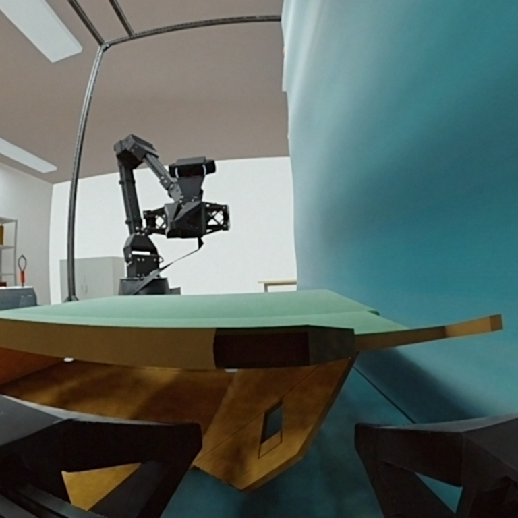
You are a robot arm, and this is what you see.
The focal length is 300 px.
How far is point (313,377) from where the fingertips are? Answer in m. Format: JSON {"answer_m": 0.031}
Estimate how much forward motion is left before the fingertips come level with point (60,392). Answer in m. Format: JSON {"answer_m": 0.094}
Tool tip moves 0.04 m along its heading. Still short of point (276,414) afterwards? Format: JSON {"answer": true}
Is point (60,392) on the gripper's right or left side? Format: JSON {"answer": "left"}
